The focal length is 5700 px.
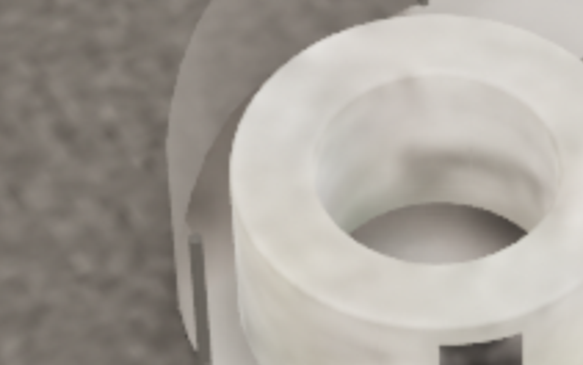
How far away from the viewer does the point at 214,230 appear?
0.611 m

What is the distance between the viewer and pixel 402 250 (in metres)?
0.608

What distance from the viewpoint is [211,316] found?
60.3cm

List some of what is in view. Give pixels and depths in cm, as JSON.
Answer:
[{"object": "small clear tape roll", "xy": [465, 175], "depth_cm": 60.8}]

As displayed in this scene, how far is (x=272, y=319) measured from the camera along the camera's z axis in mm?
588

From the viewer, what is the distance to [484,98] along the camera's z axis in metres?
0.598

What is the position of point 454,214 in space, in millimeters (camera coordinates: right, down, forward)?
(17, 3, 611)

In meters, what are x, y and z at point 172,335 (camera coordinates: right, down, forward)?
(-0.013, 0.016, 0.604)

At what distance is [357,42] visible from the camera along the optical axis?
60.0 centimetres

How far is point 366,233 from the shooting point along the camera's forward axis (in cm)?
61.0

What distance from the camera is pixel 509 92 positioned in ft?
1.951
